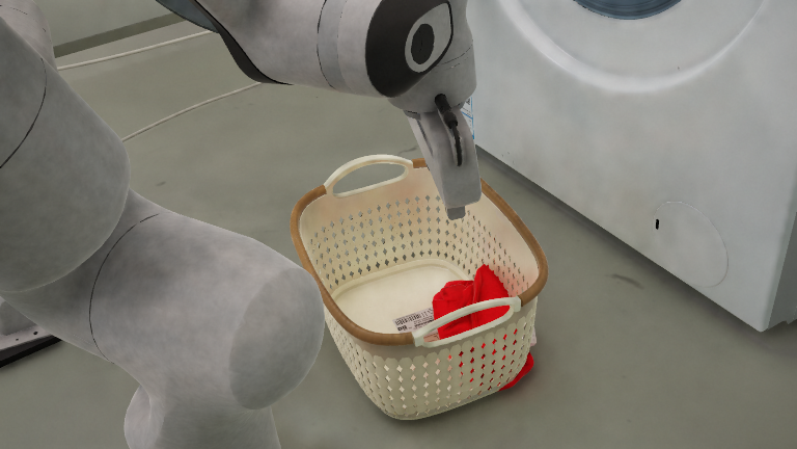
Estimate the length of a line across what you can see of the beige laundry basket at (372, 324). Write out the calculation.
Real span: about 31.7 cm
Edge pixels: (379, 154), (482, 397)
Apparent span = sqrt((482 - 379)^2 + (397 - 154)^2) = 264 px
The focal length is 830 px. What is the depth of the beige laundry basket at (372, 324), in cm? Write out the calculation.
Distance = focal length * real span / apparent span = 830 * 31.7 / 264 = 99.7 cm
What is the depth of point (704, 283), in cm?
96.1
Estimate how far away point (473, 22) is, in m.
1.146
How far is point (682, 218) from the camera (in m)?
0.946
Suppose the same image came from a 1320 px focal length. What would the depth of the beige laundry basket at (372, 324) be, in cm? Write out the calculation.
Distance = focal length * real span / apparent span = 1320 * 31.7 / 264 = 158.5 cm
